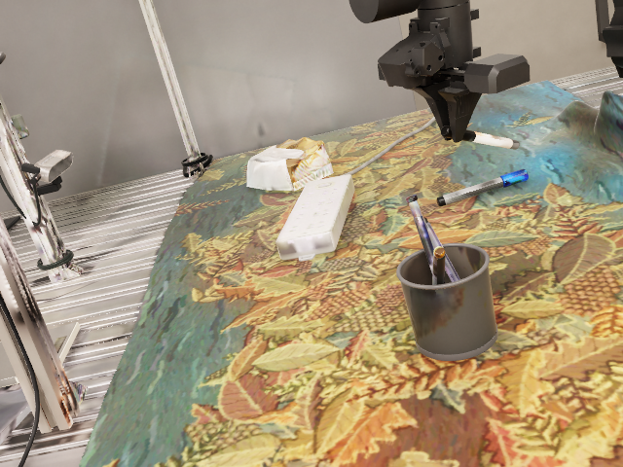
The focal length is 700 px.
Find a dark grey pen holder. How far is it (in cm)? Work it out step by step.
Position in the image: (450, 331)
Opposite edges: (409, 313), (491, 292)
Size in the image = √((491 - 409)² + (313 - 292)²) = 85 px
Physical size ≈ 7.6 cm
Distance from the camera = focal length × physical size / size in the image = 700 × 7.6 / 85 = 62.6 cm
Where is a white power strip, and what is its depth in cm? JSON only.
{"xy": [328, 215], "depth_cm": 96.6}
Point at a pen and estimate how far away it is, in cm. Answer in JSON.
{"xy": [427, 245], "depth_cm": 66.2}
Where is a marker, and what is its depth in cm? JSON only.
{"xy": [493, 140], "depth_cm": 85.2}
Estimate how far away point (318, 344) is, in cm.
71.5
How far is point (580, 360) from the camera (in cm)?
58.8
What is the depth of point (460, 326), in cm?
61.5
